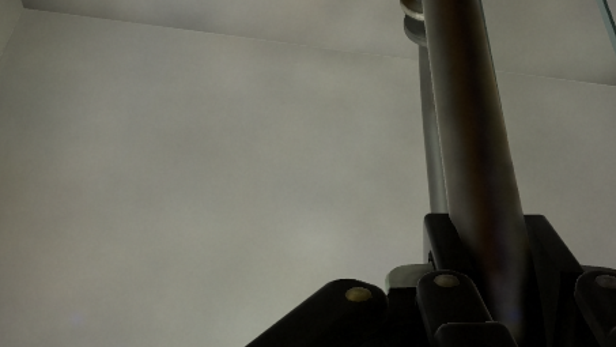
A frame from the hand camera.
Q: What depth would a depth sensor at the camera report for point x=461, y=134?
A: Roughly 0.167 meters.
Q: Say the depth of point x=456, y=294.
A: It's about 0.119 meters away.
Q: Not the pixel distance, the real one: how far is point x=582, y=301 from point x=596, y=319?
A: ~0.008 meters
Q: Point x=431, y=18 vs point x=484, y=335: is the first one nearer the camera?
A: no
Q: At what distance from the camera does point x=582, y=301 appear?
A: Point x=582, y=301 sits about 0.120 meters away.
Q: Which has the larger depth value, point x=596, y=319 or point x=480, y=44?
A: Probably point x=480, y=44.
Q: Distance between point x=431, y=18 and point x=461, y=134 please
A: Approximately 0.051 meters.
